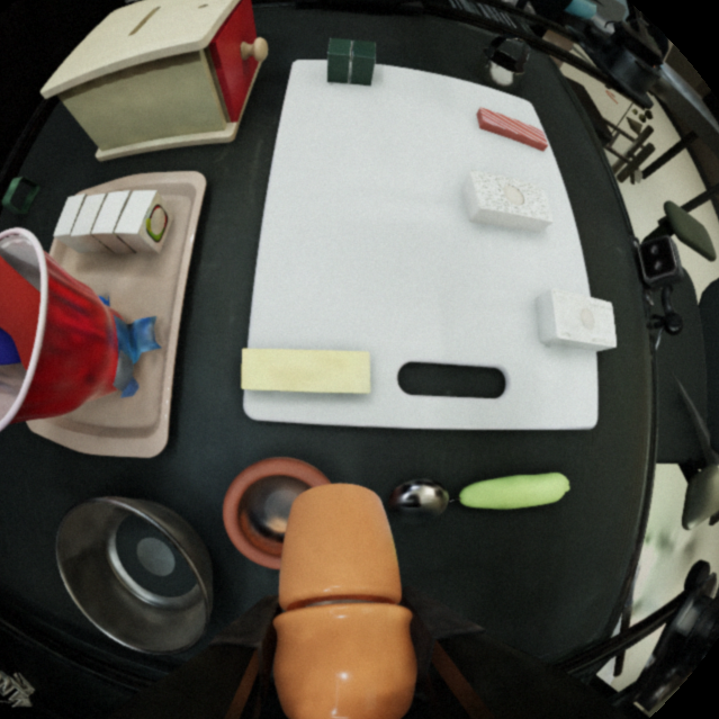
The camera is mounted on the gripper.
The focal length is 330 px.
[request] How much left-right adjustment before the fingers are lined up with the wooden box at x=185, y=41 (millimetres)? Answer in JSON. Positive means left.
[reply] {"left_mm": 93}
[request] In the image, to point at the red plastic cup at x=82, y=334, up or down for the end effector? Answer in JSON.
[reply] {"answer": "up"}
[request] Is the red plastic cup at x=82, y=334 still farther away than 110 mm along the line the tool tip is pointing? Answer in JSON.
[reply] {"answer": false}
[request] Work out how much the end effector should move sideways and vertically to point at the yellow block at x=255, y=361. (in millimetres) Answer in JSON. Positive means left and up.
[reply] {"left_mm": 45, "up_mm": 55}
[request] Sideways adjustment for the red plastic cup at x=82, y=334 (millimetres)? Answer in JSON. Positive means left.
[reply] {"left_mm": 124}
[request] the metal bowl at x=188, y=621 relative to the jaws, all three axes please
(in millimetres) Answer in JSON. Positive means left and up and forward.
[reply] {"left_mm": 100, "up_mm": -119, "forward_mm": 61}
